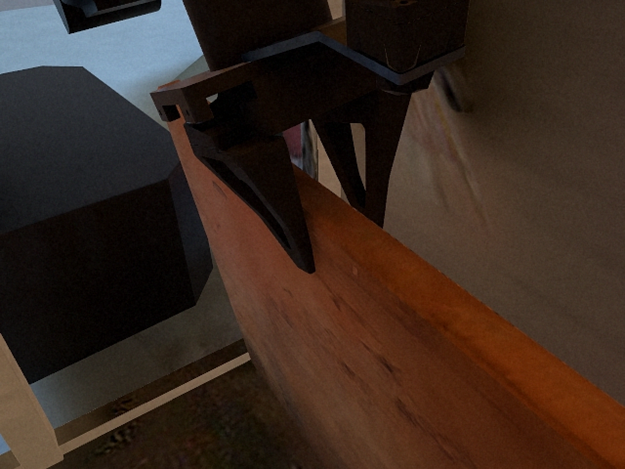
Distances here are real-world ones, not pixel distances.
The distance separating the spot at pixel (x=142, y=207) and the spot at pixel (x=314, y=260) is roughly 42.1 centimetres.
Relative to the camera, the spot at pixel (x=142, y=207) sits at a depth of 60.2 centimetres.
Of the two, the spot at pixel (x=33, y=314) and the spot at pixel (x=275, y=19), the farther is the spot at pixel (x=33, y=314).
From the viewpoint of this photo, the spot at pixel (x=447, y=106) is 36.0 centimetres away.
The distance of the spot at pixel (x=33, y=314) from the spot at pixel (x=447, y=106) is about 50.6 centimetres.
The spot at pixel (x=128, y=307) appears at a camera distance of 65.5 centimetres.
